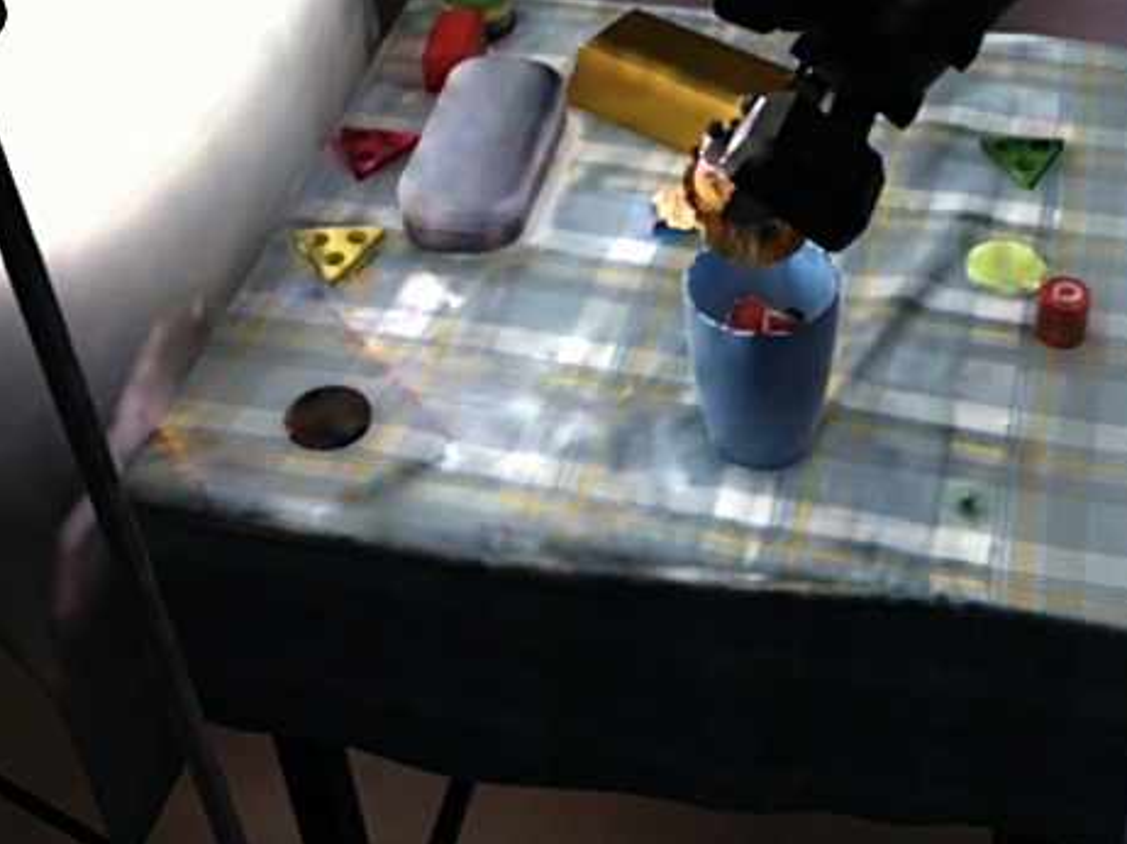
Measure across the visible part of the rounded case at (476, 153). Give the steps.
Actual size ≈ 7.9 cm
Edge pixels: (424, 131), (543, 182)
Apparent size = √((543 − 424)² + (182 − 131)²) = 129 px
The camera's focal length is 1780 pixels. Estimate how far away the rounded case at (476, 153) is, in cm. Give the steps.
Depth = focal length × actual size ÷ apparent size = 1780 × 7.9 ÷ 129 = 109.0 cm
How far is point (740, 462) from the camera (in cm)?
90.7
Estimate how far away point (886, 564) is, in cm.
86.2
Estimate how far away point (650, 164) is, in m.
1.117
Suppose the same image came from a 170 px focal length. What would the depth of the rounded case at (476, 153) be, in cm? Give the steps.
Depth = focal length × actual size ÷ apparent size = 170 × 7.9 ÷ 129 = 10.4 cm
